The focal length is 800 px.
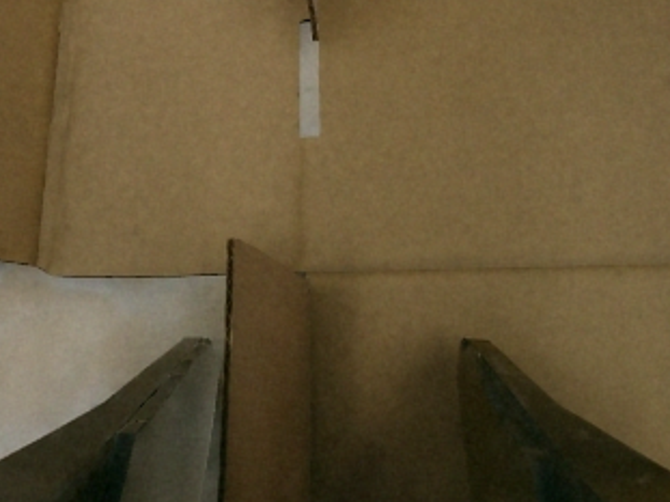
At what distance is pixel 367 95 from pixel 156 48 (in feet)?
0.161

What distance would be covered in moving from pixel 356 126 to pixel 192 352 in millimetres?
65

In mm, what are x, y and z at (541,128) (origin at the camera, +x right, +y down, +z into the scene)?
(45, -27, 174)

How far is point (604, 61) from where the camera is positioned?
0.583 feet

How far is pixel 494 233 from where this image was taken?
16.8 cm

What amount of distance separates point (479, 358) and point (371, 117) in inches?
2.59

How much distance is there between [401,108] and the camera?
17.6 cm

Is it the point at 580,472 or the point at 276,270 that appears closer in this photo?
the point at 580,472

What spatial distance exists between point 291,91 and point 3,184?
2.50 inches

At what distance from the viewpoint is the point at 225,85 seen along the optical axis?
0.586 ft

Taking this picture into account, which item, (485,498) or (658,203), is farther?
(658,203)

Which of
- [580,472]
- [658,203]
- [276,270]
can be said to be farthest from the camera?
[658,203]

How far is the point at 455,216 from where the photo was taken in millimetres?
169

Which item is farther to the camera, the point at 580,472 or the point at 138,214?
the point at 138,214

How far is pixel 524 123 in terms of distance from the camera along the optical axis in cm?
17.4

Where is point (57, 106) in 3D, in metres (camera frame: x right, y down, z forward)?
(-0.061, -0.032, 0.176)

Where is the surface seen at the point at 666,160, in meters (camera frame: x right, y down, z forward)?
(0.071, -0.019, 0.171)

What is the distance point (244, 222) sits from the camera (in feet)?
0.557

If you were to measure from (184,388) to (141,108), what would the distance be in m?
0.076

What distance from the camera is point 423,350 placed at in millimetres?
162

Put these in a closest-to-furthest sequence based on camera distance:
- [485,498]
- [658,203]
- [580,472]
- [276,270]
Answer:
[580,472]
[485,498]
[276,270]
[658,203]

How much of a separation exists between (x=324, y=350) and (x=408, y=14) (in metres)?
0.079

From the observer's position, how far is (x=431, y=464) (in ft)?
0.511
